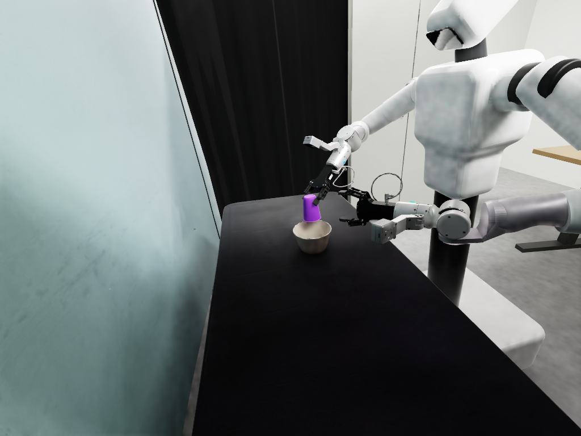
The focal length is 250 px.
Input: Work out how far the spot at 226,187 is from the camera's viewpoint.
Output: 223 centimetres.
Input: Range to the spot at 243,173?
Output: 218 centimetres.
Input: Which is farther from the spot the photo was taken from, the spot at 158,161 or the purple cup near 310,208?
Output: The spot at 158,161.
Input: what is distance of the spot at 155,137 to the camera
Output: 120 centimetres.
Input: How far back from the lens is the spot at 478,302?
Output: 112 centimetres.
Input: What distance separates the purple cup near 310,208 from the spot at 383,54?
Output: 160 centimetres.
Input: Checking: how far is the spot at 247,37 from my camera right now?
Output: 176 centimetres.
